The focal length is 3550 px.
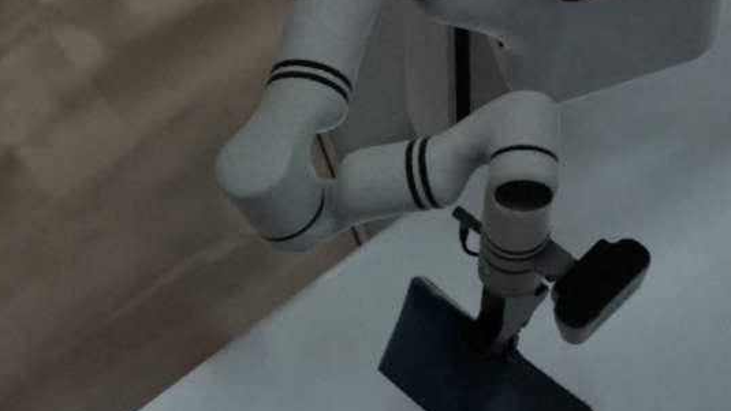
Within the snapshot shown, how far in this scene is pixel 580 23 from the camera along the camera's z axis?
3.116m

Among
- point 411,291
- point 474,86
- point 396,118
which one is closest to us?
point 411,291

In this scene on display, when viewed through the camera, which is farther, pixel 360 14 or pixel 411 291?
pixel 411 291

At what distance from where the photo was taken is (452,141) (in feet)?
9.259

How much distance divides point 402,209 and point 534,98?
139 mm

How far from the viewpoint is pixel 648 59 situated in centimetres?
323.0

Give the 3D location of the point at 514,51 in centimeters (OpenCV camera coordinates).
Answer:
(13.3, -13.8, 317.0)

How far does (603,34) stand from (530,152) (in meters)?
0.389

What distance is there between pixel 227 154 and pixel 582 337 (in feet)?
1.077

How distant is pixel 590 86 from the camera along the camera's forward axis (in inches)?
127.58

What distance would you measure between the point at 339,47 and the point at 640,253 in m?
0.299

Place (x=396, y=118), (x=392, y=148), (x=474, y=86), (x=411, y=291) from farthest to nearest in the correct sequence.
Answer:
(x=396, y=118), (x=474, y=86), (x=411, y=291), (x=392, y=148)

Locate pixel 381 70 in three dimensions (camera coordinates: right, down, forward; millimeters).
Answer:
(19, -153, 4015)

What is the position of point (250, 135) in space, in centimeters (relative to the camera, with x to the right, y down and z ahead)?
(-9.2, -5.6, 285.2)

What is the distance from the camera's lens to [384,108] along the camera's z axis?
3995 mm

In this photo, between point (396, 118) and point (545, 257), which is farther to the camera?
point (396, 118)

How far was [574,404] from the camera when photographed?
3.087m

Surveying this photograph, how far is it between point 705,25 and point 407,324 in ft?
1.253

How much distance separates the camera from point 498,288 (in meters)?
2.955

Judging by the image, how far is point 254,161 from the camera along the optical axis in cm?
283.1

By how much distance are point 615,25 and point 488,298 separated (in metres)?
0.303

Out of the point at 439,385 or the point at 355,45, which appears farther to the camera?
the point at 439,385

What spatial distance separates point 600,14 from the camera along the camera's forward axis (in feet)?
10.214
